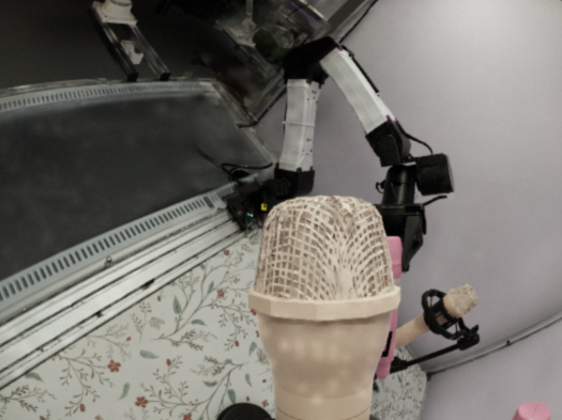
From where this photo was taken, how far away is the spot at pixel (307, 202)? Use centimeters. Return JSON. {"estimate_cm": 8.9}
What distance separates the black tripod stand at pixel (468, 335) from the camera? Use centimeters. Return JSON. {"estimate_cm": 40.6}
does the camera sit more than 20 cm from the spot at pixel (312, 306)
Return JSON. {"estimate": false}
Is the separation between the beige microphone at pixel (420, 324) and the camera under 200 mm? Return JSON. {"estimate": false}
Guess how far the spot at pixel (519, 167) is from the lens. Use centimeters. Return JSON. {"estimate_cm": 57.4}
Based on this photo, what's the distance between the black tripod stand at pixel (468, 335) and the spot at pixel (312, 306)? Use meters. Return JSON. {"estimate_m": 0.485}
